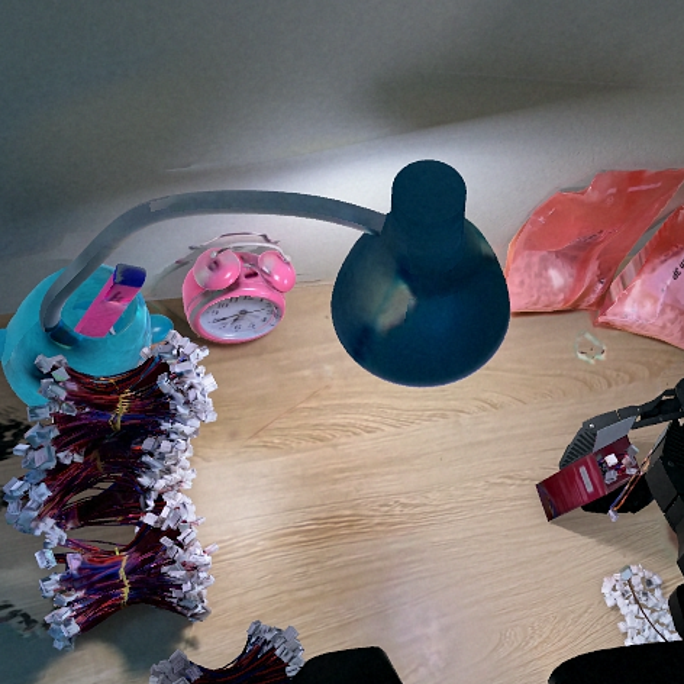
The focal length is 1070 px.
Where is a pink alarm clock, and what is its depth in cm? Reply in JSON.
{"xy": [242, 294], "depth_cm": 91.2}
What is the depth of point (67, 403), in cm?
75.4
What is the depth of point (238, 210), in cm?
64.8
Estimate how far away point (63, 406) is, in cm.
74.7
